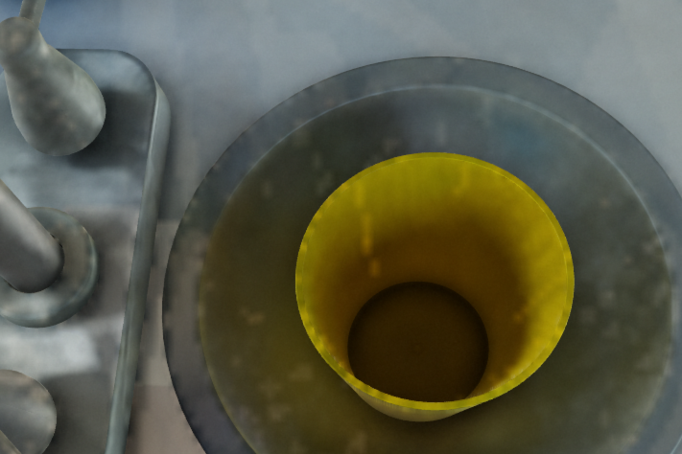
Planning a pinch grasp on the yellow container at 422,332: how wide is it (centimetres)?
Approximately 7.8 centimetres.
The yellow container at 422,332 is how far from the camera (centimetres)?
Approximately 33.6 centimetres.
